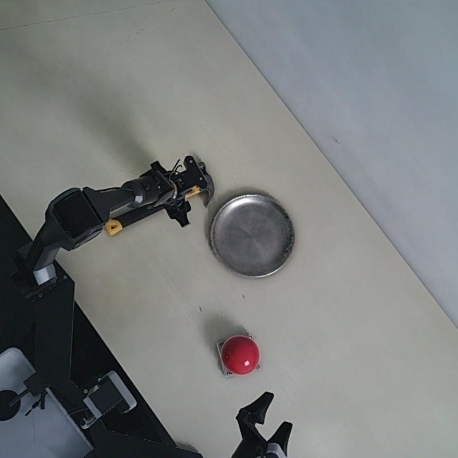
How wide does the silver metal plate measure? The silver metal plate: about 0.7 feet.
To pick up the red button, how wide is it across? Looks like 0.3 feet.
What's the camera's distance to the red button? Approximately 6.5 feet.
